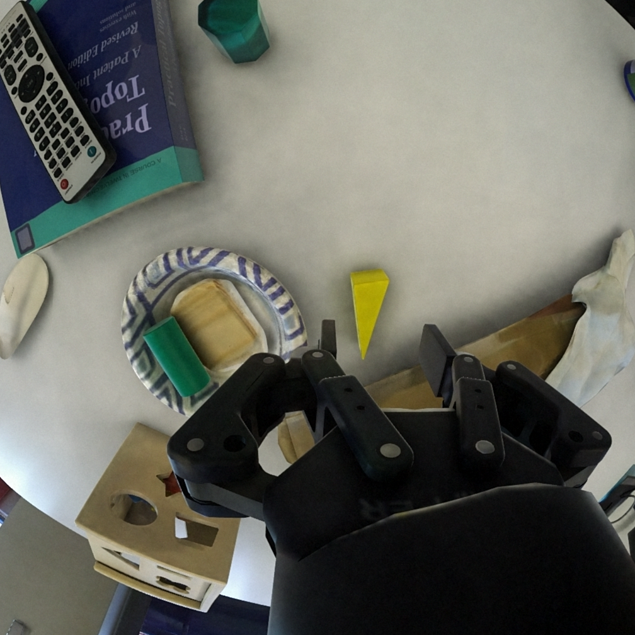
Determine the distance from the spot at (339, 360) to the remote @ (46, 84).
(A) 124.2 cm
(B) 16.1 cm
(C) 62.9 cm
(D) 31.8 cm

D

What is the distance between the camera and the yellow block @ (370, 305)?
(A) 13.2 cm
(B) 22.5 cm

B

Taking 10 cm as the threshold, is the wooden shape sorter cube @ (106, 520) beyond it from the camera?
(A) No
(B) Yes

B

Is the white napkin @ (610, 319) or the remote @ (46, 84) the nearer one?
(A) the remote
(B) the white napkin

A

